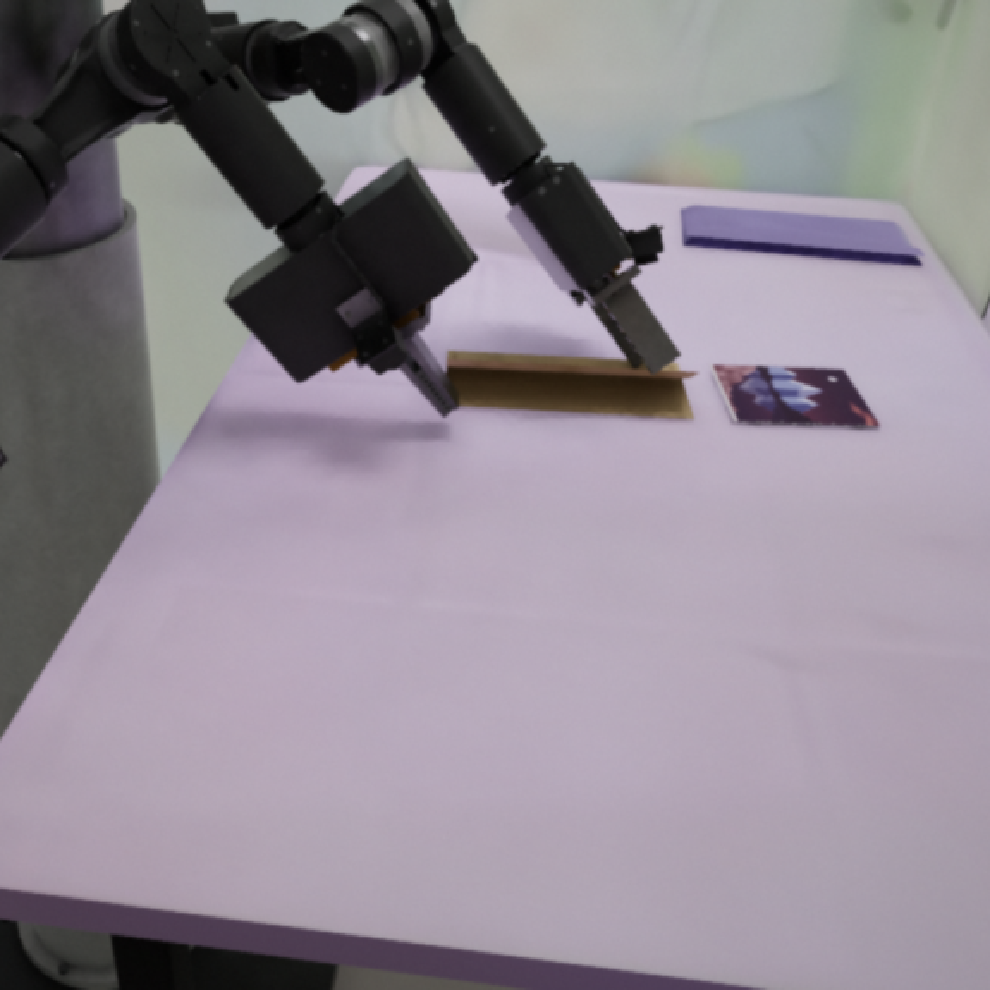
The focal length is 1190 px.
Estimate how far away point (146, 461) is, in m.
0.989
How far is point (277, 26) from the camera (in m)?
0.873
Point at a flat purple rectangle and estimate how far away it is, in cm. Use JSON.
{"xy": [707, 231], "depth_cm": 114.7}
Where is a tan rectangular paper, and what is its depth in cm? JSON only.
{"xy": [494, 385], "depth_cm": 87.9}
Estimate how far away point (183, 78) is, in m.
0.694
